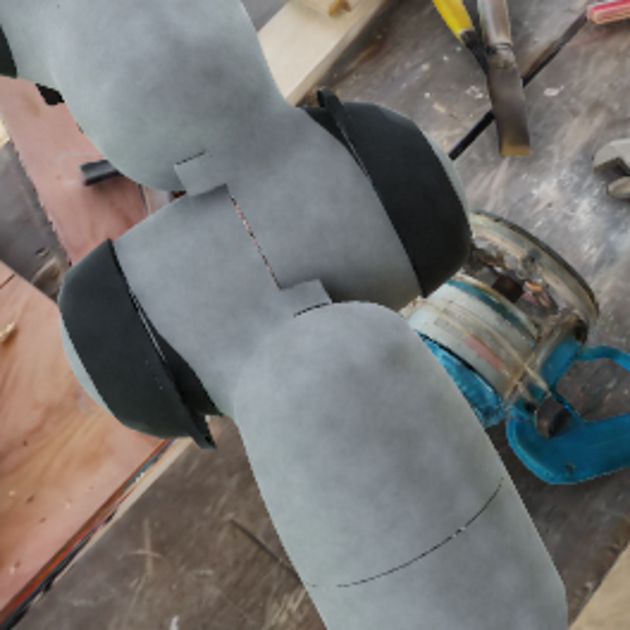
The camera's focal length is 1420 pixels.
Of the point at (63, 201) and the point at (332, 445), the one with the larger depth is the point at (63, 201).
The point at (332, 445) and the point at (273, 461) sit about 0.03 m from each other.
From the camera's viewpoint, the closer of the point at (273, 461) and the point at (39, 385) is the point at (273, 461).
Between the point at (320, 268) and the point at (507, 58), the nearer to the camera turns out to be the point at (320, 268).
